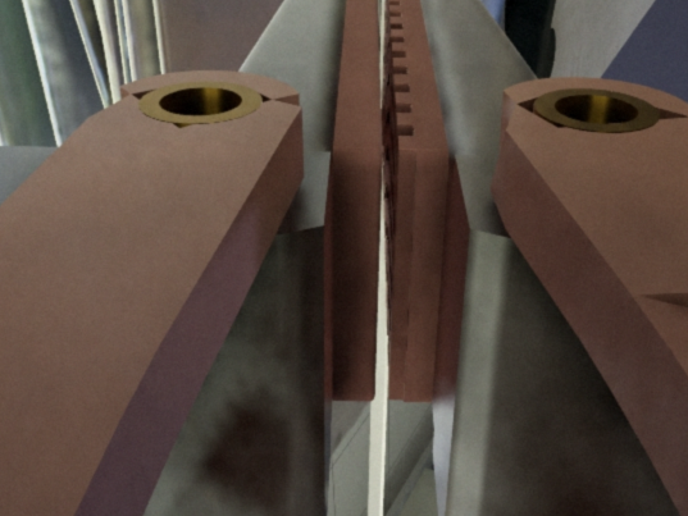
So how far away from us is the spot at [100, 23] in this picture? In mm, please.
171 mm
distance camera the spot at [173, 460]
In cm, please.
4.9 cm
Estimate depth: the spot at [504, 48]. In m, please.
0.070 m
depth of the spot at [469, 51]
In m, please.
0.069 m
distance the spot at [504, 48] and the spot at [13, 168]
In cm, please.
3.9 cm
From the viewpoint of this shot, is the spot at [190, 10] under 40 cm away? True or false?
true
